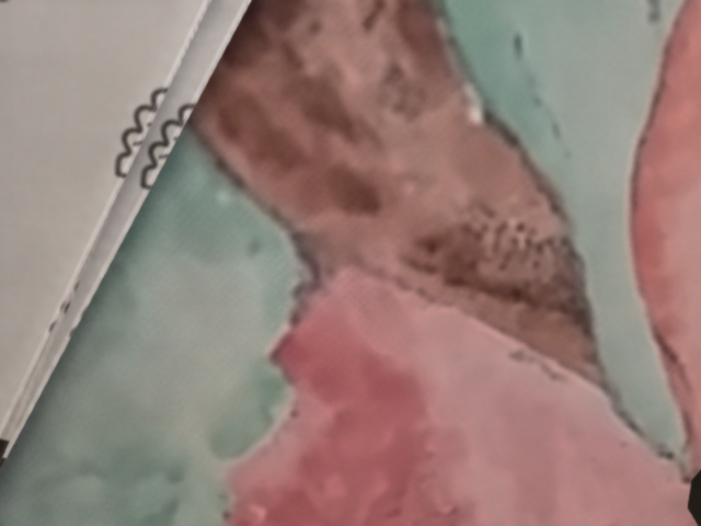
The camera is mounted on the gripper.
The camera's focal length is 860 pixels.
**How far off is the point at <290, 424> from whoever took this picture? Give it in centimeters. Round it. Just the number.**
15

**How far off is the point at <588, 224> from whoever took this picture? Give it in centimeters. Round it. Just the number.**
15

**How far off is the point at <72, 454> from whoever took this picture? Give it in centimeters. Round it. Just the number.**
15

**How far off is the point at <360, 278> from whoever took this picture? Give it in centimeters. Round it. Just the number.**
14

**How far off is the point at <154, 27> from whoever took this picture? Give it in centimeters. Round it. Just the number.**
12

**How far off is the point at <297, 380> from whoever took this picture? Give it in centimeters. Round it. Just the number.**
15

